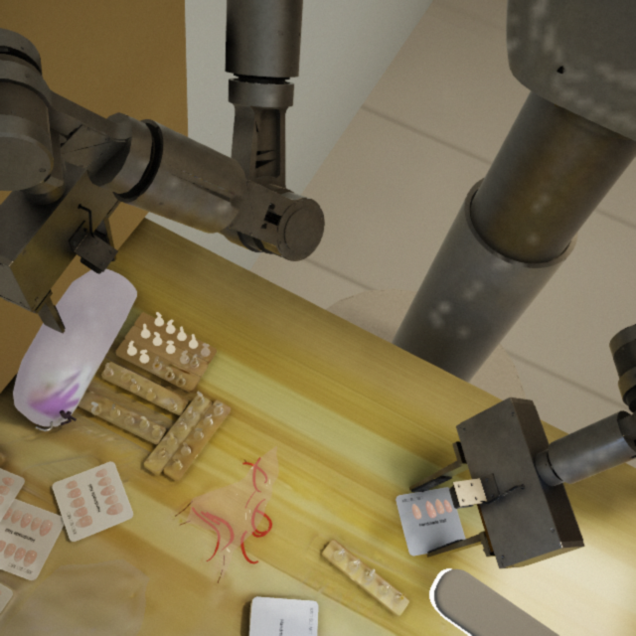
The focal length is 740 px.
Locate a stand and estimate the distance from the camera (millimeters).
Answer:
[120,422], 912 millimeters

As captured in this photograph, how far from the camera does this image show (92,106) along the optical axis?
80.7cm

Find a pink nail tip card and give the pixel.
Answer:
[82,508]

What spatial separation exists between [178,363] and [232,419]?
0.102m

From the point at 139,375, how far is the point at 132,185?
413 millimetres

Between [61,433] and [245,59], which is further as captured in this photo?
[61,433]

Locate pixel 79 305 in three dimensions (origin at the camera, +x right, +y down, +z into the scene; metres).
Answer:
(-0.283, -0.015, 0.886)

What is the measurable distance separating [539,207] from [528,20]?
0.253m

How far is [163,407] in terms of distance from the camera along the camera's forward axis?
3.073ft

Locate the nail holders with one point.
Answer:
(217, 419)

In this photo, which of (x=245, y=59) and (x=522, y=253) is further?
(x=522, y=253)

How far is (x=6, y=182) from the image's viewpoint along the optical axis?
51.8 centimetres

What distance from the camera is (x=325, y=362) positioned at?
39.52 inches

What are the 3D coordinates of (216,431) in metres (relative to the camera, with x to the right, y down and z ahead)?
(-0.128, 0.143, 0.933)

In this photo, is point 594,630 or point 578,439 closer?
point 578,439

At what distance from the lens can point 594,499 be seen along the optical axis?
0.965m

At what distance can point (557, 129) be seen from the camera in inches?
31.14

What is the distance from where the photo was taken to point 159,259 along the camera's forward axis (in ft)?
3.423

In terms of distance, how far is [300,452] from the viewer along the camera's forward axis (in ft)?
3.072

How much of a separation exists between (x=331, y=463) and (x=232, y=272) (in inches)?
12.02
